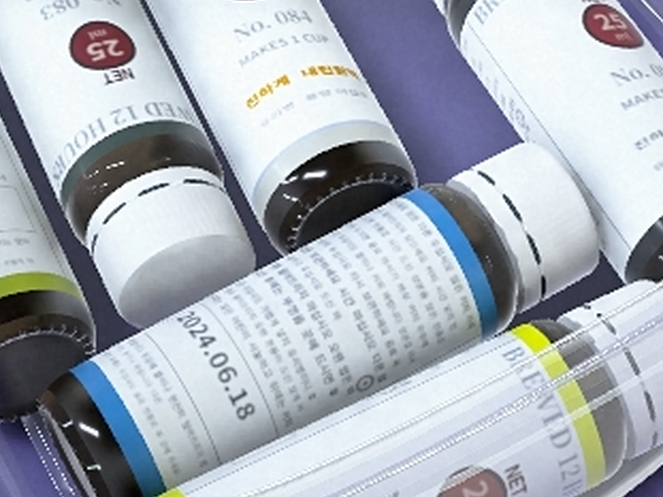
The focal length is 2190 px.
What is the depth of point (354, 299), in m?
0.297
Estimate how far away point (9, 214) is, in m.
0.310
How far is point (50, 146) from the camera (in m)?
0.322
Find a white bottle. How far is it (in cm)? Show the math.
Position in the image: (301, 73)
Edge pixels: (194, 92), (331, 21)
Span in the image = √((331 - 194)² + (92 - 21)²) = 154 px
Real span ≈ 2.3 cm
Depth = focal length × real span / span in the image = 2190 × 2.3 / 154 = 32.7 cm
